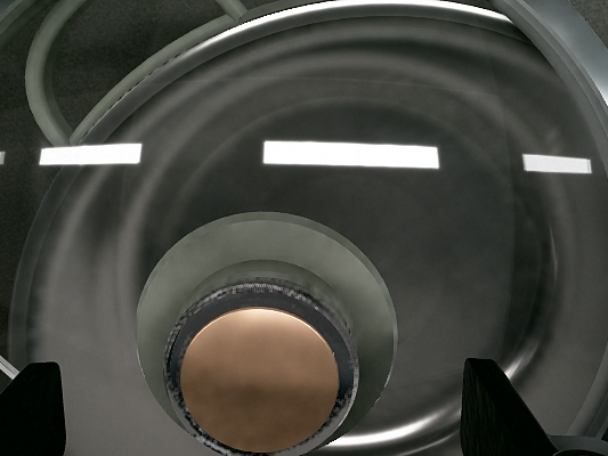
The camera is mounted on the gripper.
**Question:** At what distance from the camera does pixel x=371, y=288 appear?
A. 18 cm
B. 37 cm
C. 166 cm
D. 78 cm
**Answer:** A. 18 cm

**Question:** What depth would a depth sensor at the camera report for pixel x=582, y=57?
A. 32 cm
B. 19 cm
C. 11 cm
D. 56 cm
**Answer:** B. 19 cm

**Question:** I want the one farther from the camera, pixel x=573, y=53 or pixel x=213, y=392.
A. pixel x=213, y=392
B. pixel x=573, y=53
**Answer:** B. pixel x=573, y=53

**Question:** What's the depth to pixel x=305, y=268?
A. 17 cm
B. 11 cm
C. 27 cm
**Answer:** A. 17 cm

**Question:** What's the distance to pixel x=296, y=241 from the camera position?
A. 73 cm
B. 17 cm
C. 35 cm
D. 8 cm
**Answer:** B. 17 cm

